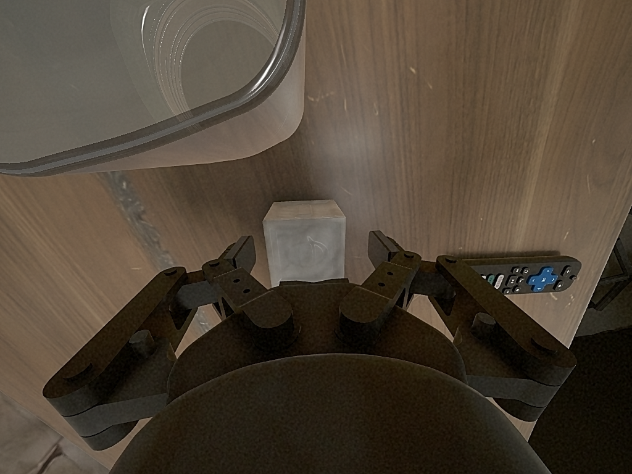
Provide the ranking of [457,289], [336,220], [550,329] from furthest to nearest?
[550,329] → [336,220] → [457,289]

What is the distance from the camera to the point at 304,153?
0.531ft

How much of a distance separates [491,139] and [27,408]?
2.008ft

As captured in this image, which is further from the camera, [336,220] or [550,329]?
[550,329]

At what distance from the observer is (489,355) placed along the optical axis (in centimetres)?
6.0

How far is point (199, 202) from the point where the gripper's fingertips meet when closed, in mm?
104

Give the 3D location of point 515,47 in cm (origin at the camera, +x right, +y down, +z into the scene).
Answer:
(14.5, -13.7, 14.4)

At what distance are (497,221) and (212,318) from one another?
12.41 inches

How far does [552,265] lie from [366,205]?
0.200 metres

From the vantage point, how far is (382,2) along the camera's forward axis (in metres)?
0.130

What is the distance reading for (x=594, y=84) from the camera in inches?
6.15

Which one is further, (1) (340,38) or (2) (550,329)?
(2) (550,329)

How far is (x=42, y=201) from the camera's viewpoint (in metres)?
0.163

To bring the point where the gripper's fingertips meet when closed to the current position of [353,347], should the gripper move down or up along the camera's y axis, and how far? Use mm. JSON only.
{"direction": "down", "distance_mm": 28}

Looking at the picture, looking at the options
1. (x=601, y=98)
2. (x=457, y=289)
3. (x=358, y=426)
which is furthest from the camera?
(x=601, y=98)

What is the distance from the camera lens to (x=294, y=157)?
16.2 centimetres

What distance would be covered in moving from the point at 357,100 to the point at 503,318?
158 millimetres

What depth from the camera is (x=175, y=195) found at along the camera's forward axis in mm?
168

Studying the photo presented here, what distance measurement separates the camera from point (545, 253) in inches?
8.51

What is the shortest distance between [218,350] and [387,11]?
21.1cm

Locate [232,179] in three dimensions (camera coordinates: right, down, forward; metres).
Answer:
(-0.070, -0.048, 0.166)

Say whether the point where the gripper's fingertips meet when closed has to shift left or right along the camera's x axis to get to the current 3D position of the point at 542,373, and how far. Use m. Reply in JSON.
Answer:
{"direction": "right", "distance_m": 0.063}

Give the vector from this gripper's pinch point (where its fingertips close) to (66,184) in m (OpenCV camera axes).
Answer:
(-0.197, -0.046, 0.005)

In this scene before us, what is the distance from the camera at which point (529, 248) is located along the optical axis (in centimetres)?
21.2

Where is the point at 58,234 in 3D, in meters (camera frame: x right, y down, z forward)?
(-0.226, -0.002, 0.174)

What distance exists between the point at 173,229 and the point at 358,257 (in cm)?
17.6

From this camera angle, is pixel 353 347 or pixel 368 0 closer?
pixel 353 347
